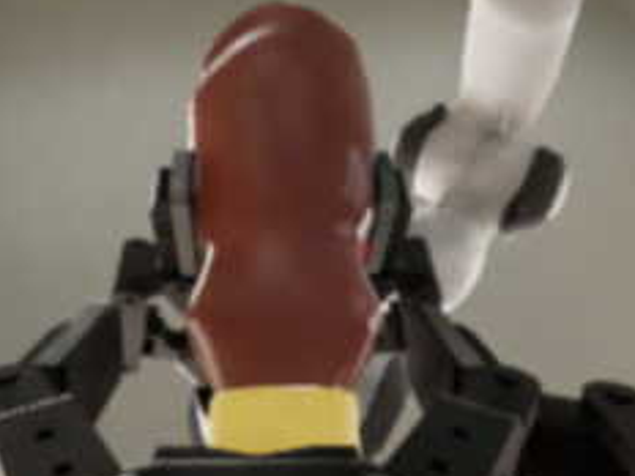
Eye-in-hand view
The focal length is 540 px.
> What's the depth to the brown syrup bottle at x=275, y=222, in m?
0.142 m
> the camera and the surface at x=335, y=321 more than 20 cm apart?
No
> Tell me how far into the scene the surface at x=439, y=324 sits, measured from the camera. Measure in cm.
13.2 cm
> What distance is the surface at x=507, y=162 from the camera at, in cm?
64.0 cm
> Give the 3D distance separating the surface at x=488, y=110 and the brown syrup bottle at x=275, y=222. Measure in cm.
57.4 cm
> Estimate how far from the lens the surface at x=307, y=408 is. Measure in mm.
129 mm
